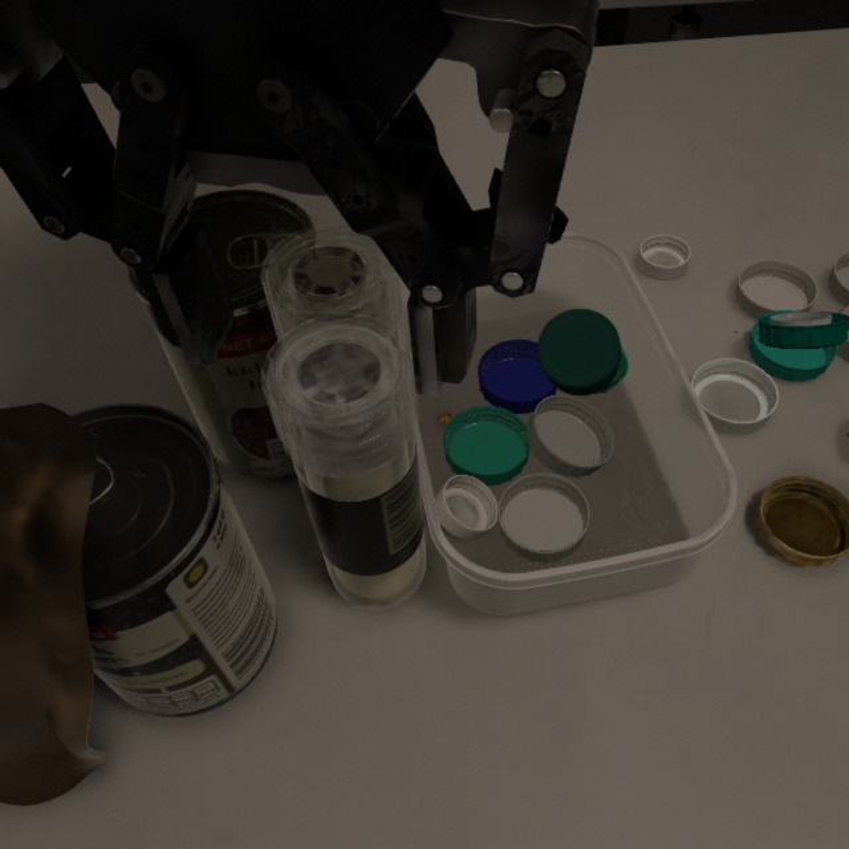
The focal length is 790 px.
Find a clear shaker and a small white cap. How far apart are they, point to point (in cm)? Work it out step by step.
Clear shaker: at (329, 369), depth: about 23.8 cm
Small white cap: at (455, 502), depth: about 35.2 cm
Difference in the image plane: about 6.7 cm
Depth difference = 35.2 - 23.8 = 11.4 cm
Total distance = sqrt(difference in the image plane^2 + depth difference^2) = sqrt(6.7^2 + 11.4^2) = 13.2 cm
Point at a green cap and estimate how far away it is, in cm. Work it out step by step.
Position in the image: (592, 353)
Edge pixels: (579, 309), (579, 394)
Apparent span = 394 - 309 = 85 px
True span: about 4.1 cm
Depth = focal length * true span / apparent span = 790 * 4.1 / 85 = 38.1 cm
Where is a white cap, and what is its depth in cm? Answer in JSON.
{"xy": [724, 381], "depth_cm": 39.9}
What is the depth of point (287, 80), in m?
0.142
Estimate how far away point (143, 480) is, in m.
0.256
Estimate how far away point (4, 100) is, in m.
0.170
